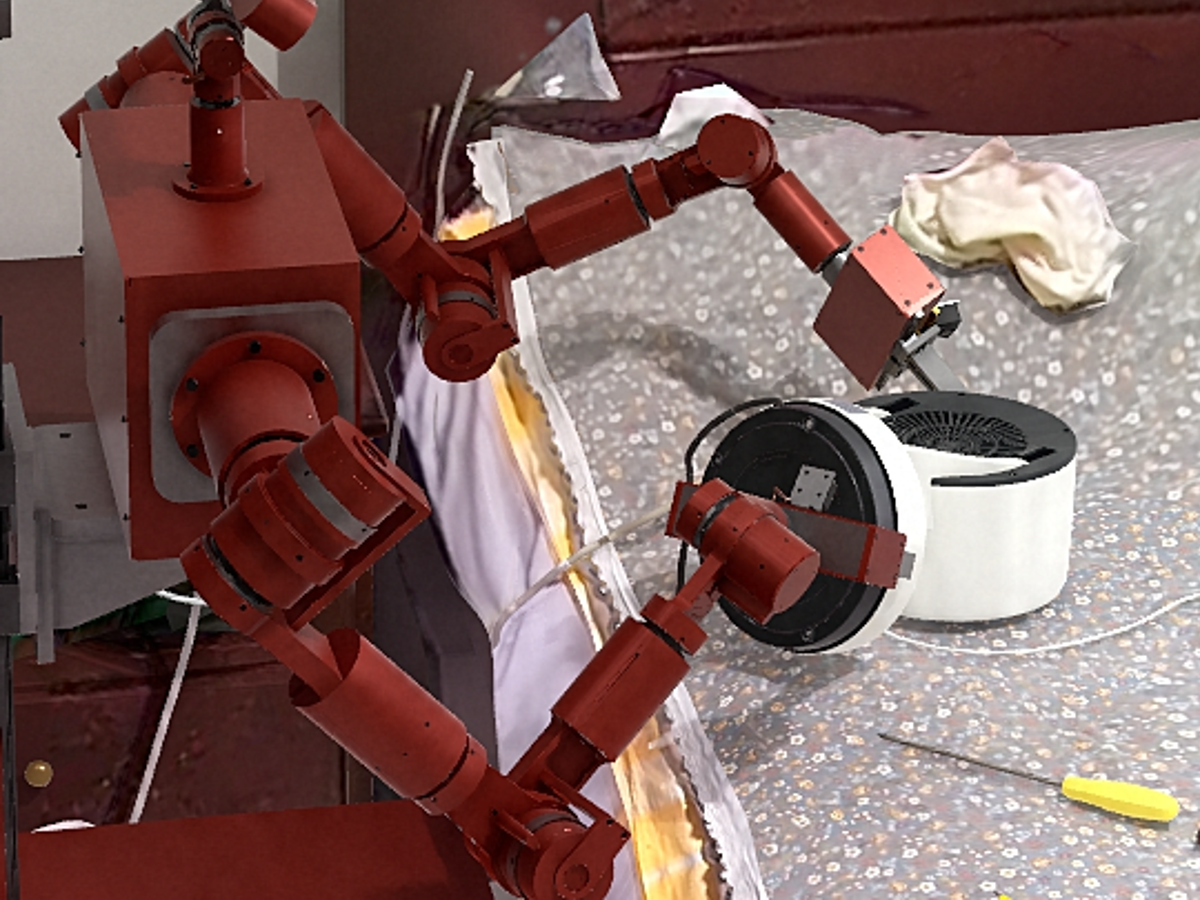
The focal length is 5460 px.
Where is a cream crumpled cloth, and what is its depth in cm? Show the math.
Location: (965, 198)
Edges: (913, 173), (1122, 268)
Size in the image = √((1122 − 913)² + (268 − 173)²) = 230 px
Actual size ≈ 20.2 cm
Depth = focal length × actual size / size in the image = 5460 × 20.2 / 230 = 479.5 cm
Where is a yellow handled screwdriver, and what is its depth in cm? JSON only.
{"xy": [1158, 807], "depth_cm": 405.4}
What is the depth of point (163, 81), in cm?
429.5
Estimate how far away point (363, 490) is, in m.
3.64
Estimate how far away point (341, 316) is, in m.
3.84
